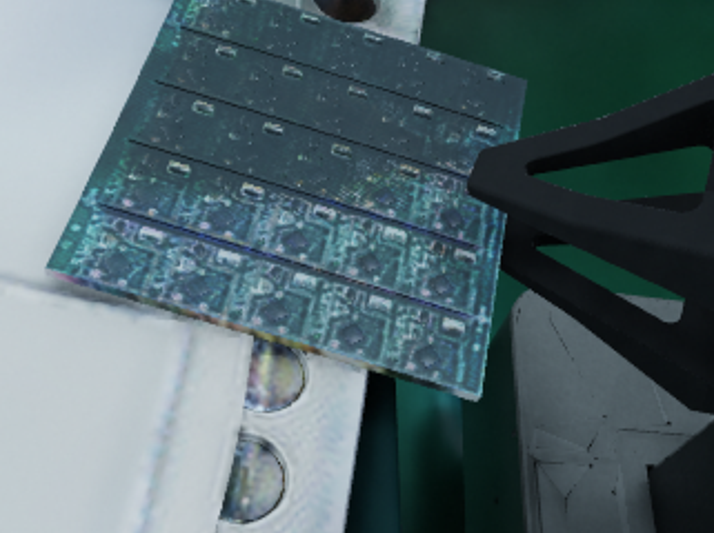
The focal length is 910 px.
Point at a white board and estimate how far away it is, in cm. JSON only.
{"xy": [296, 474], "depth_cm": 21.8}
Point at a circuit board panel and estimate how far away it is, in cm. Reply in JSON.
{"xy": [348, 196], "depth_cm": 25.7}
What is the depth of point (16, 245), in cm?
23.2
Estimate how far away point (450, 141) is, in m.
0.276
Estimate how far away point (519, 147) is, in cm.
24.2
